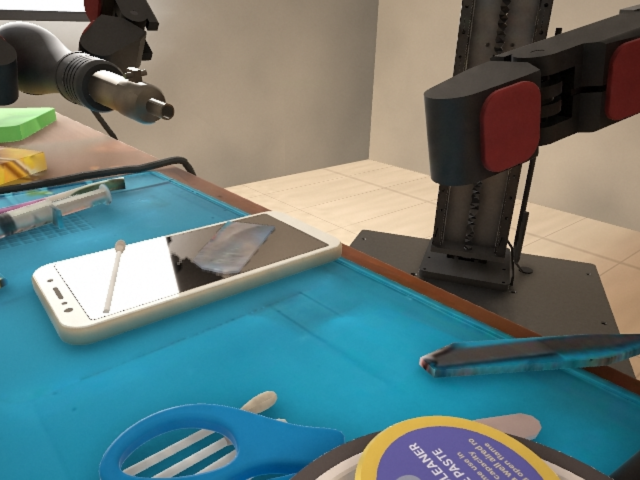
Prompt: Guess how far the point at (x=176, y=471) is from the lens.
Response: I'd say 134 mm.

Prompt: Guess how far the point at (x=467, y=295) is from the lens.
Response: I'd say 920 mm.

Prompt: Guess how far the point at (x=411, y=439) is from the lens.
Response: I'd say 103 mm.

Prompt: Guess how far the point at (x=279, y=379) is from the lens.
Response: I'd say 178 mm.

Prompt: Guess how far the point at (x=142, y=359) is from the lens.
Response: I'd say 186 mm.

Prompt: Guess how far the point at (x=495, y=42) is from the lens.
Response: I'd say 857 mm.

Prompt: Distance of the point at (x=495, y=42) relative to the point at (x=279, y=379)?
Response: Close to 848 mm.

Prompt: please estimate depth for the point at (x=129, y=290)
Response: Estimated at 215 mm.

